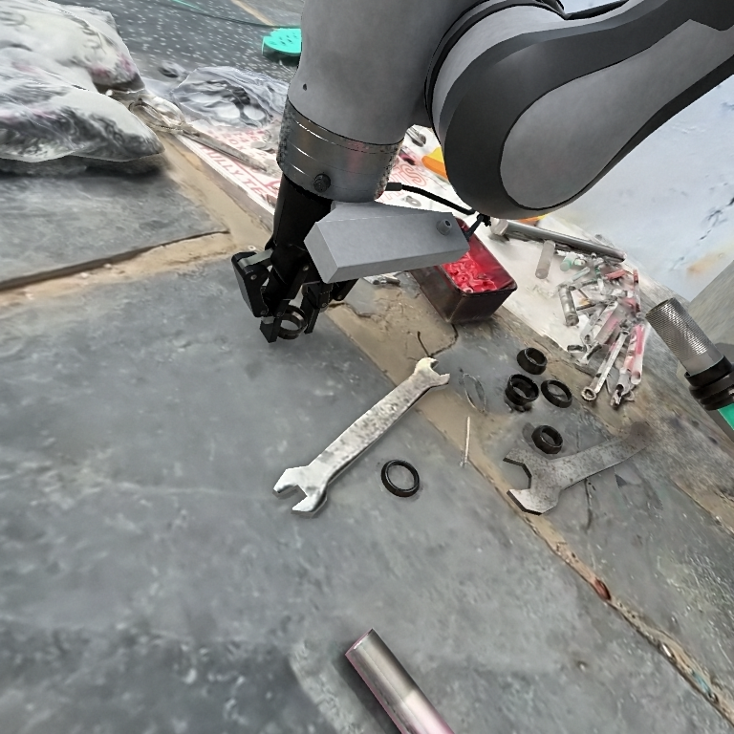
Let me know how far beyond the pink bicycle fork at (381, 680) the large grey wrench at (617, 449) sits along the viewing direction. 0.246 meters
How far away from the viewer does the long silver wrench at (426, 377) sit? 0.526 meters
Is pixel (721, 27) nearer than 0.4 meters to the camera or not? yep
How far from the camera would you say pixel (36, 44) is? 0.679 meters
farther from camera: pixel (401, 53) or pixel (313, 195)? pixel (313, 195)
How far are the large grey wrench at (617, 449) and the pink bicycle fork at (381, 680) from each other? 0.385 meters
